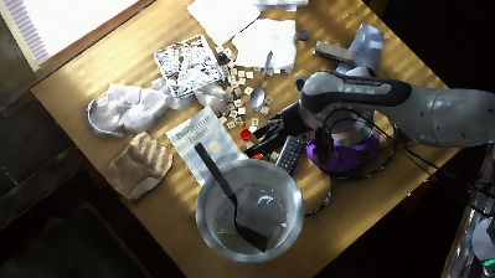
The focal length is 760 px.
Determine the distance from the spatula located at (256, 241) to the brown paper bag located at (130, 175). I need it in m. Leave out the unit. 0.39
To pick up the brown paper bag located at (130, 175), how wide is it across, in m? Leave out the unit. 0.18
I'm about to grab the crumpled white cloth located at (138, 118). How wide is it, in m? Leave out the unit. 0.13
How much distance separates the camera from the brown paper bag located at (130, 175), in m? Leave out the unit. 2.04
